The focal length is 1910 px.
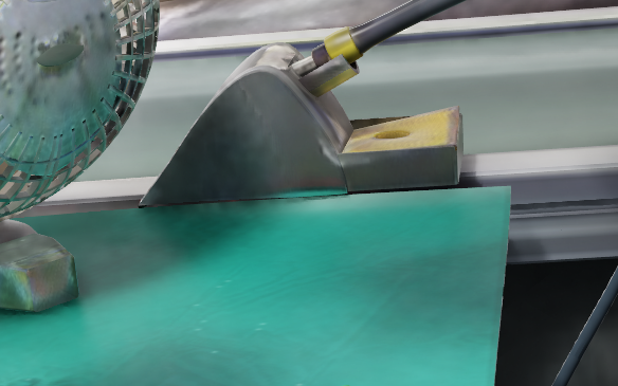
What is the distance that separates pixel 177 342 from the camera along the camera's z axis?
0.875 metres

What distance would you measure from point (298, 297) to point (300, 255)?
0.066 metres

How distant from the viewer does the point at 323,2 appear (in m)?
1.588

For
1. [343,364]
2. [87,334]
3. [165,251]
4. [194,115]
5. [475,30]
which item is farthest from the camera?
[475,30]

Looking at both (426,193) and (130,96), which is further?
(426,193)

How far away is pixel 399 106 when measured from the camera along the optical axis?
1.308m

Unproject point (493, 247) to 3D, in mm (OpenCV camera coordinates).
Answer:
(93, 28, 963)

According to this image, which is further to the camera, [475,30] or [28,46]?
[475,30]

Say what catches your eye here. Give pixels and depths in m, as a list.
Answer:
- soldering iron stand (250, 118): 1.051 m
- yellow sponge (441, 120): 1.095 m

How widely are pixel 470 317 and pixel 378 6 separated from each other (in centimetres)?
73.8

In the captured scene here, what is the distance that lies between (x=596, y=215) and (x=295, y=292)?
0.735 ft

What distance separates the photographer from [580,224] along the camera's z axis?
42.26 inches

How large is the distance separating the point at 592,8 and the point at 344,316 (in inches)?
27.68

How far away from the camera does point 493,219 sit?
1.006 m

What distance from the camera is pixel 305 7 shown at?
1.591 metres

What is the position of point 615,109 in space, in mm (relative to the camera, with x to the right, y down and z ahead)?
(199, -54, 1240)

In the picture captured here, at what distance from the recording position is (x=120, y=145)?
50.23 inches

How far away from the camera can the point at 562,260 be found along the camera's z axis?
3.549ft
